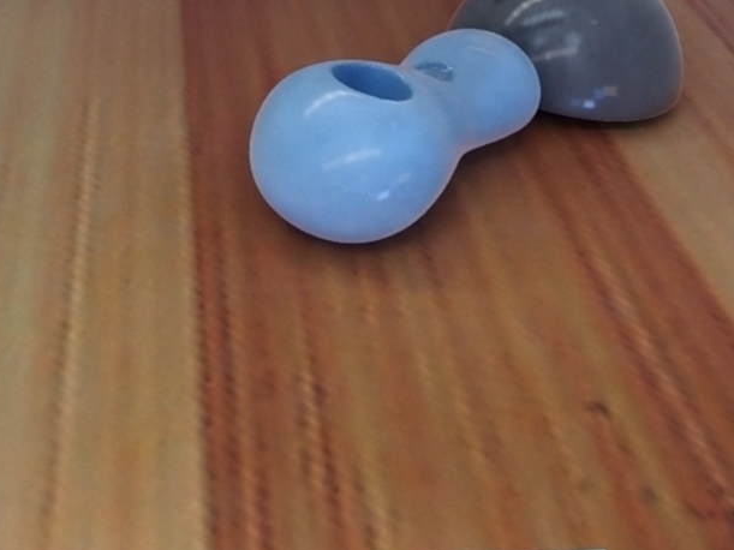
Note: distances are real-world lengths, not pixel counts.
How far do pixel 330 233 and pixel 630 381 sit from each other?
35 millimetres

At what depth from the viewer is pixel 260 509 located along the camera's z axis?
92mm

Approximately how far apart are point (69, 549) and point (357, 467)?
0.03 metres

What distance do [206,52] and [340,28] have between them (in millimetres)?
23

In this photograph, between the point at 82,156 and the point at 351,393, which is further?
the point at 82,156

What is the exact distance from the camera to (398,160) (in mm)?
115

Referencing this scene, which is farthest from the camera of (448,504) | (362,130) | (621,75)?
(621,75)

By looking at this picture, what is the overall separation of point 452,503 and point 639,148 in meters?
0.07

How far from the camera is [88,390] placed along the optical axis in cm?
10.1

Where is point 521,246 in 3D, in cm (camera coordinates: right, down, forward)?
(1.8, -0.3, 12.8)

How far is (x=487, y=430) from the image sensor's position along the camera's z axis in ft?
0.34

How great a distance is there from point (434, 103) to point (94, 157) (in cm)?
4.3

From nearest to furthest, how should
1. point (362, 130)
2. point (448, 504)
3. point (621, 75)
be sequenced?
point (448, 504) < point (362, 130) < point (621, 75)

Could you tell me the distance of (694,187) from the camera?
0.14 metres

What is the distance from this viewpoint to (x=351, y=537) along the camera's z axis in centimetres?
9.0

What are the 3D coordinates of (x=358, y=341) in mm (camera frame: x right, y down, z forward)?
(-1, 7, 111)

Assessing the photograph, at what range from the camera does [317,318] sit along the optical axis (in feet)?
0.37

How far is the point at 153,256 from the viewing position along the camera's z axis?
118mm

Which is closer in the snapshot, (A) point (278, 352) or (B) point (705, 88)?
(A) point (278, 352)

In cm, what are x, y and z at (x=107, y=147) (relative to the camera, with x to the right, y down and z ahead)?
(-3.2, -1.6, 13.5)

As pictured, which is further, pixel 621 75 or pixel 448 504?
pixel 621 75

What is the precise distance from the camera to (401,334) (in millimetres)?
112
